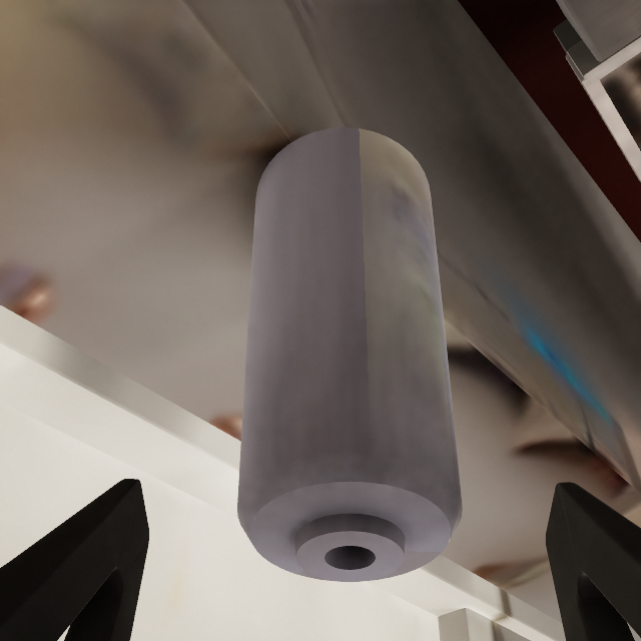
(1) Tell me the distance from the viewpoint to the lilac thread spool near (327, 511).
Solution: 0.111 meters.
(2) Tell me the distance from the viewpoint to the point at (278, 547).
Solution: 0.120 meters.
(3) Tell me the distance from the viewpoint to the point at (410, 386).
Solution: 0.120 meters.
